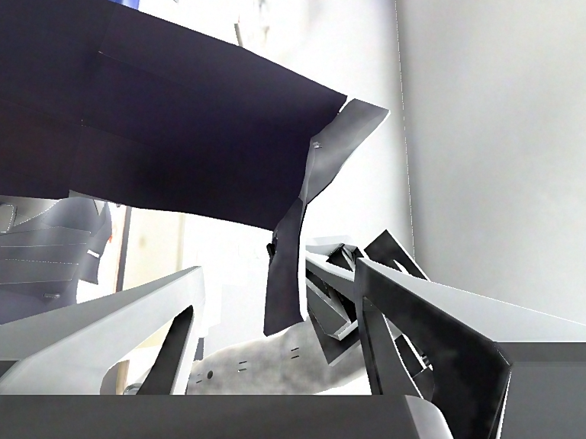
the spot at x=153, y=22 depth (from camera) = 19.5 centimetres
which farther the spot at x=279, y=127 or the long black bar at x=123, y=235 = the long black bar at x=123, y=235
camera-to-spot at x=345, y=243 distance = 27.4 centimetres
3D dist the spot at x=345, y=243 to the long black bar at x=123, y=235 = 96.0 centimetres
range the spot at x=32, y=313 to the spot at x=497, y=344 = 74.3 centimetres
